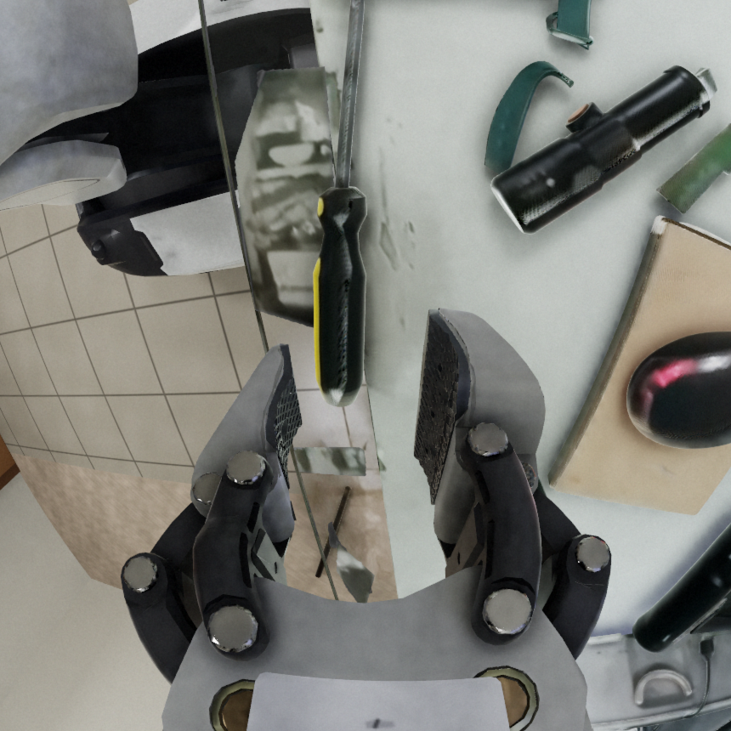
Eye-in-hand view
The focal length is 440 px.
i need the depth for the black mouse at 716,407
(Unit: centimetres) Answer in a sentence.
That's 15.0 cm.
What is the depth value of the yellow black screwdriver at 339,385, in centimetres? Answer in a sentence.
The yellow black screwdriver at 339,385 sits about 20.3 cm away.
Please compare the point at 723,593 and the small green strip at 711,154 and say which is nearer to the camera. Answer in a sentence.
It looks like the small green strip at 711,154 is nearer.
